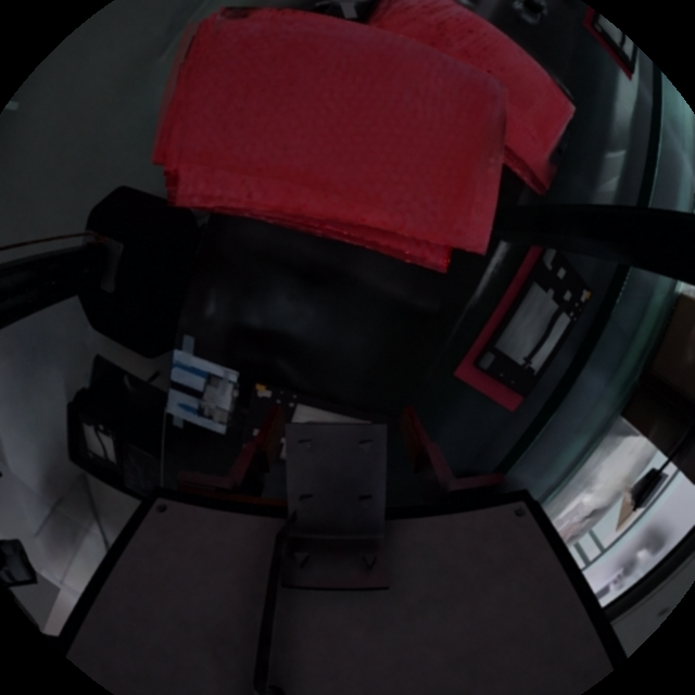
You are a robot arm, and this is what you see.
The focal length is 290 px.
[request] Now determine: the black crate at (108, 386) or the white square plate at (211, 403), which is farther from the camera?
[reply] The black crate
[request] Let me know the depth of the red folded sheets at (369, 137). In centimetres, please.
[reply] About 19.0 centimeters
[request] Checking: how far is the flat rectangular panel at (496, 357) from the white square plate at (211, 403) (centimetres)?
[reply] About 47.4 centimeters
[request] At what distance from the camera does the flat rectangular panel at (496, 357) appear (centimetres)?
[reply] About 43.1 centimeters
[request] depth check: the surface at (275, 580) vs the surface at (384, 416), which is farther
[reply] The surface at (384, 416)
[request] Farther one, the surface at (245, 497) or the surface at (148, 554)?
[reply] The surface at (245, 497)
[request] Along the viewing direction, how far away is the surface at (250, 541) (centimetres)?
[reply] About 6.8 centimeters
